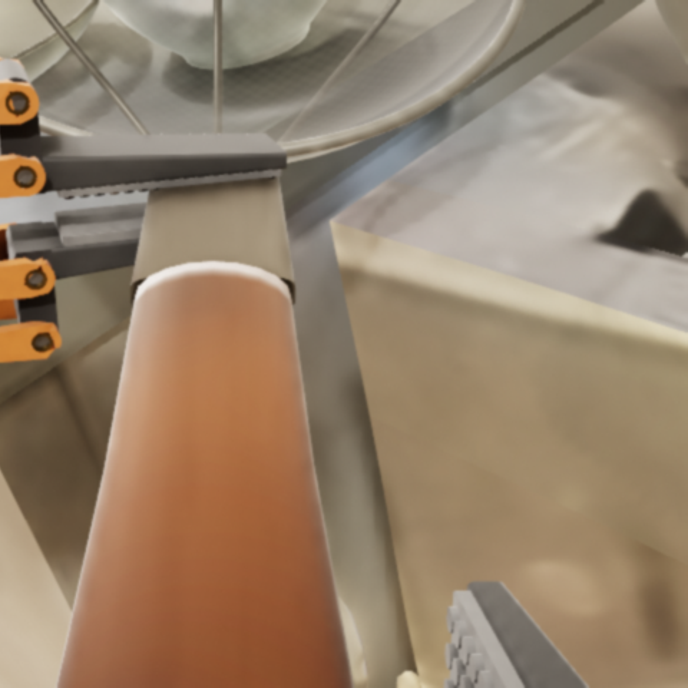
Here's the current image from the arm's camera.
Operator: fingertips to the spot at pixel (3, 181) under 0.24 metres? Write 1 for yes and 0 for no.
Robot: 1
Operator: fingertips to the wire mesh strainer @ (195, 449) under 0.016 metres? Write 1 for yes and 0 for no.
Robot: 0
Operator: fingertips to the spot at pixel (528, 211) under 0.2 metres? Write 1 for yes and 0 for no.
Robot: 0
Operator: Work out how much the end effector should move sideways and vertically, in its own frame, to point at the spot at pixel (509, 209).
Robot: 0.109 metres to the right, 0.044 metres up
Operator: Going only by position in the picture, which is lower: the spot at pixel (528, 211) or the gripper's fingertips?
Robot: the gripper's fingertips
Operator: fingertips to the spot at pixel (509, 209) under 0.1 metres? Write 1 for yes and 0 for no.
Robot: 0
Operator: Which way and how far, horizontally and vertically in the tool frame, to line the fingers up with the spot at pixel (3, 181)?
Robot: 0.056 metres to the left, 0.058 metres up
